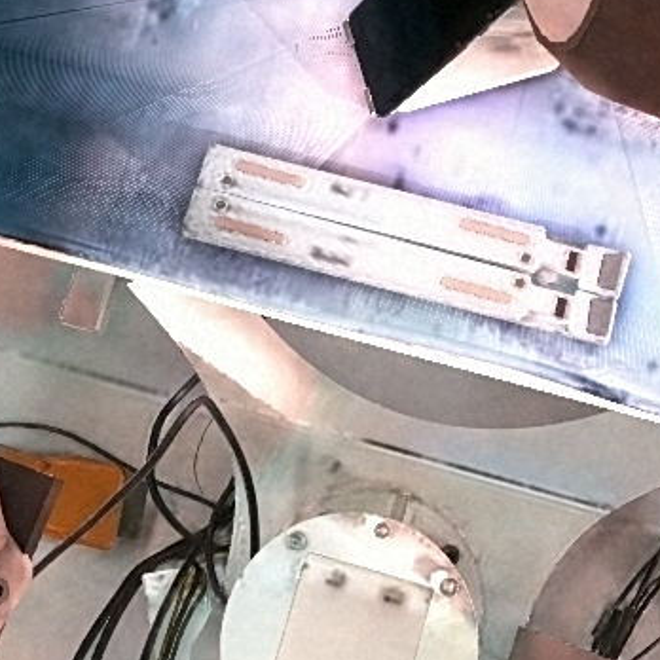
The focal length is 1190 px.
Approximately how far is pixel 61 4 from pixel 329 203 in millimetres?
230

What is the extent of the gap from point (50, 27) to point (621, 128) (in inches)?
14.95

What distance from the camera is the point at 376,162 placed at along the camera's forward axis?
0.759 m

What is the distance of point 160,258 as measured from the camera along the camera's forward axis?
755 mm

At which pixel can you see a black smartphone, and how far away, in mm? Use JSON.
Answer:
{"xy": [397, 57], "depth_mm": 723}

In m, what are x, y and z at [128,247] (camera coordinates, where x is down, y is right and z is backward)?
(-0.052, -0.127, -0.758)

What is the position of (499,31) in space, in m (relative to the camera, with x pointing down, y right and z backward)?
(-0.186, 0.106, -0.732)

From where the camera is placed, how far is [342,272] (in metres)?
0.729

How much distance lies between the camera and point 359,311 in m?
0.739

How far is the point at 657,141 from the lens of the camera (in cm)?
74.9

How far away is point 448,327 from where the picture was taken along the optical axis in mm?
733

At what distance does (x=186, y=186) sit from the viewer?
30.09 inches

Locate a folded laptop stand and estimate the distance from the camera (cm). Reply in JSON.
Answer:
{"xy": [329, 205], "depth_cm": 73.9}

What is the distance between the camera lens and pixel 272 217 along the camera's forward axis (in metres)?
0.739

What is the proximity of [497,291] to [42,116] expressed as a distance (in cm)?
31.6

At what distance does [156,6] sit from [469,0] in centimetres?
23.3
